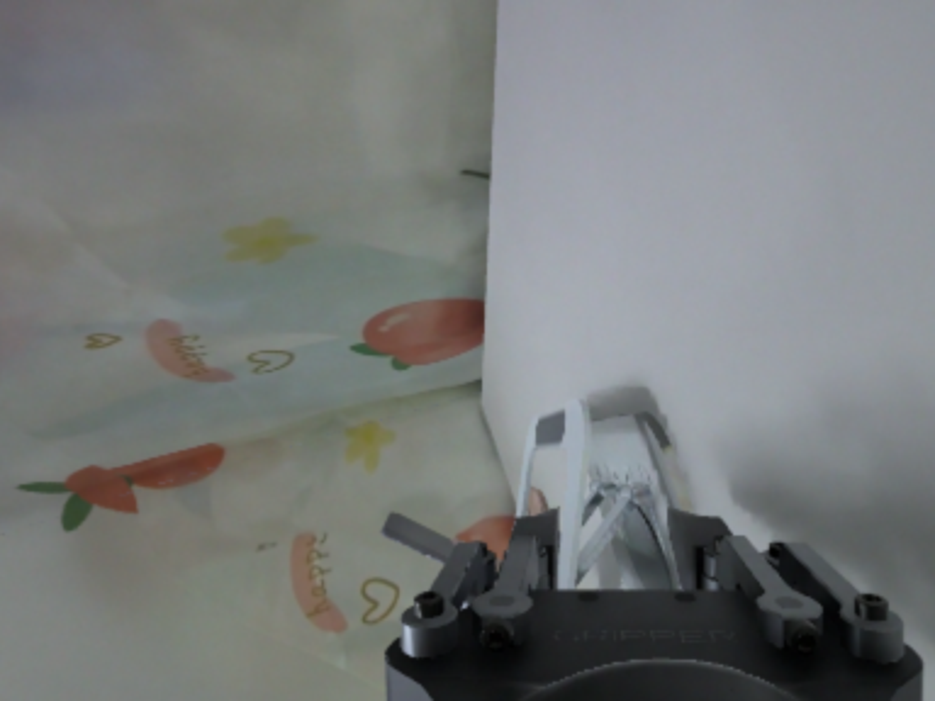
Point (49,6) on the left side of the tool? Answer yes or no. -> Yes.
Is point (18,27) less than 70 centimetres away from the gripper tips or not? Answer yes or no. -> Yes.
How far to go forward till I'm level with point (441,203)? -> 33.2 centimetres.
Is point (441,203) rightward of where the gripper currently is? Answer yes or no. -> No.
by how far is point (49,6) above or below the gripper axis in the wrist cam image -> 22.0 centimetres up.
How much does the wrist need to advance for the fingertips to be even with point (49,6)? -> 8.5 centimetres.
